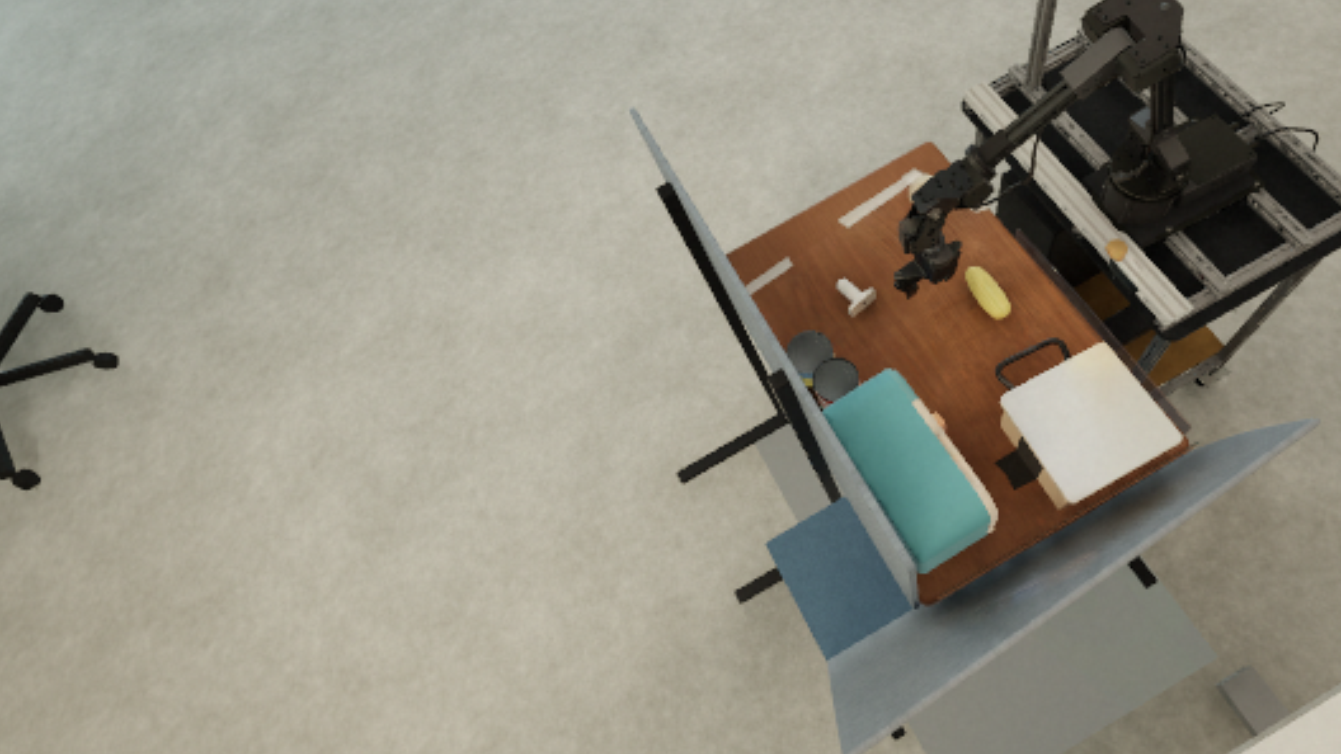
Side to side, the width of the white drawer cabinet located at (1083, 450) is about 198 mm.
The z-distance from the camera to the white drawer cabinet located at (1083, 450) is 860 mm.
